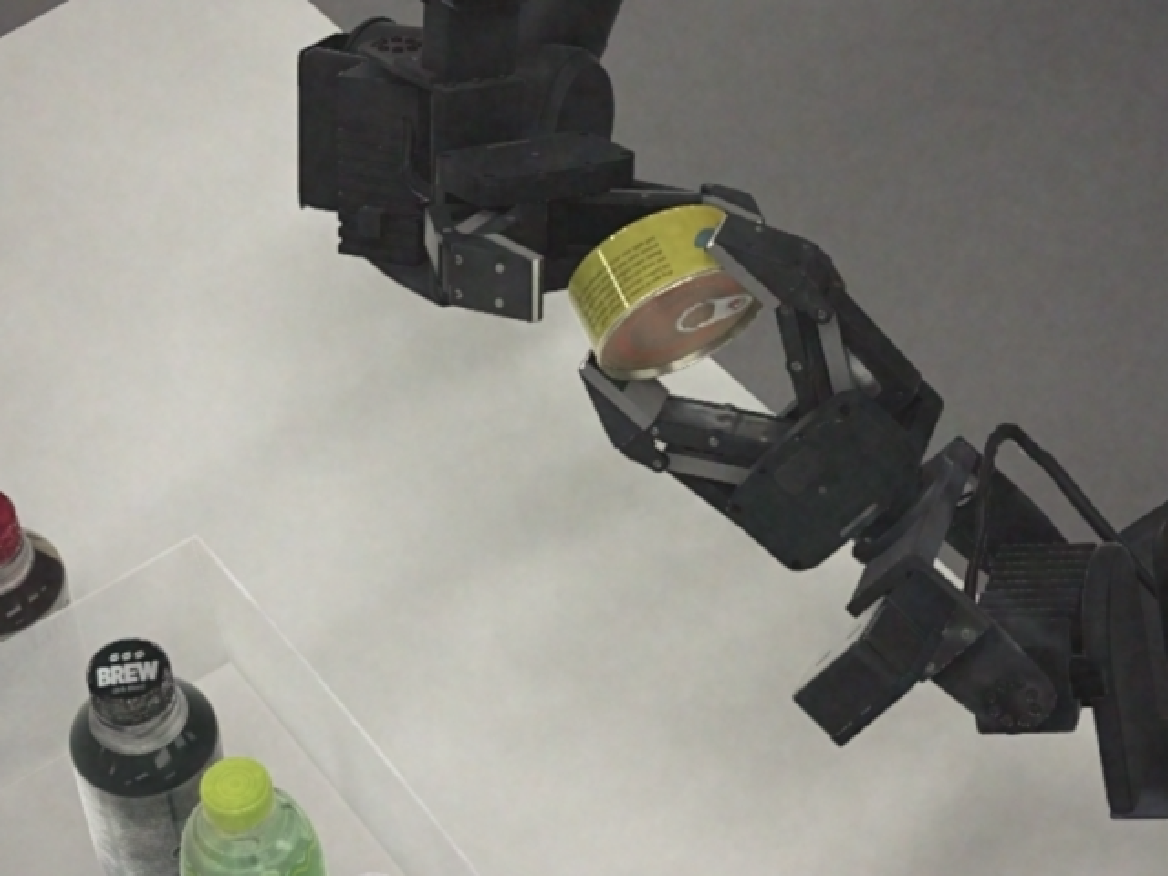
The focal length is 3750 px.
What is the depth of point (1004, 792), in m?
1.70
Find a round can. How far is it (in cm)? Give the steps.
Position in the image: (679, 314)
Endpoints: (584, 331), (721, 266)
Span in the image = sqrt((721 - 584)**2 + (331 - 266)**2) = 152 px
Real span ~ 6.4 cm
Depth = focal length * real span / span in the image = 3750 * 6.4 / 152 = 157.9 cm
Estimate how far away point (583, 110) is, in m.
1.73
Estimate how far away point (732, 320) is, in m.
1.53
